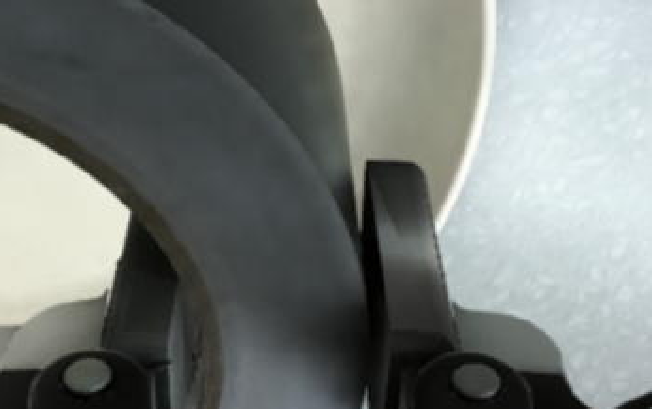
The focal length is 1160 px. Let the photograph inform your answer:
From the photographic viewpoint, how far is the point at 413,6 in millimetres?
268

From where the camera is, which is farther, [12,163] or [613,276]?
[613,276]

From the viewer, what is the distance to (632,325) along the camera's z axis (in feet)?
1.156

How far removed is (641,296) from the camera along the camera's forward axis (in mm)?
346

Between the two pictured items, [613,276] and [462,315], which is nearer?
[462,315]

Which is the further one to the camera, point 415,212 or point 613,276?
point 613,276

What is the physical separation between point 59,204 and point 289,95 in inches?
7.41

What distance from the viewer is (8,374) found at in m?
0.124

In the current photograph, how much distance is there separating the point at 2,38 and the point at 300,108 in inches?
1.32

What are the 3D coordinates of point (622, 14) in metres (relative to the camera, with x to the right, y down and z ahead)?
(0.073, -0.047, 0.289)

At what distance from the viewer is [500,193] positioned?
32.0 centimetres

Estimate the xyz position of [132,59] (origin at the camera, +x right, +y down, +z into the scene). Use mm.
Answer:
(-19, -14, 115)

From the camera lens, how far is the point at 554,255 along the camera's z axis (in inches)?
13.15

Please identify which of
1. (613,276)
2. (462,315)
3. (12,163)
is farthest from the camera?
(613,276)

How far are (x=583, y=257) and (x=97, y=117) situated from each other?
23.8cm

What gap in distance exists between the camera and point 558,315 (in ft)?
1.142

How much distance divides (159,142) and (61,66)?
0.51 inches

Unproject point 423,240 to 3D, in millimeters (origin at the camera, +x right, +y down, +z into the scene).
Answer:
(12, 4, 141)

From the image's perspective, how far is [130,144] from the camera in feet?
0.396

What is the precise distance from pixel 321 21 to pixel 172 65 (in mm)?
52

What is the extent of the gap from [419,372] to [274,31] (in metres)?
0.042

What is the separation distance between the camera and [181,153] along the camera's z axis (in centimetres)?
12.2

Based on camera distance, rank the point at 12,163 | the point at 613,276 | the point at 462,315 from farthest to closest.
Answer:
the point at 613,276
the point at 12,163
the point at 462,315
